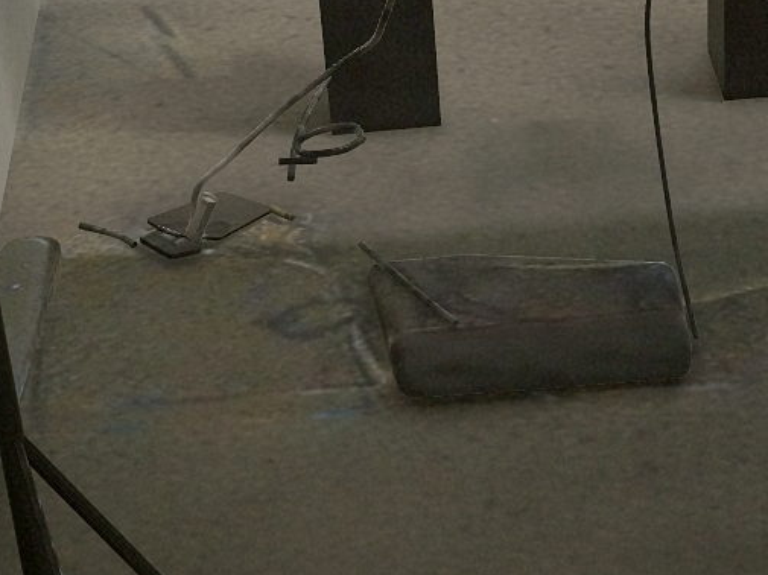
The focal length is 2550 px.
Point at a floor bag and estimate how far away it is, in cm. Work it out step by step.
Pixel: (648, 332)
Opposite edges: (380, 330), (684, 308)
Apparent size = sqrt((684 - 380)**2 + (330 - 308)**2) = 305 px
Actual size ~ 32.9 cm
Distance = focal length * actual size / apparent size = 2550 * 32.9 / 305 = 275.1 cm
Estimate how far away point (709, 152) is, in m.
3.14
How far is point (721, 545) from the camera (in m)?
2.49
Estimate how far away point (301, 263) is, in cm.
300.8
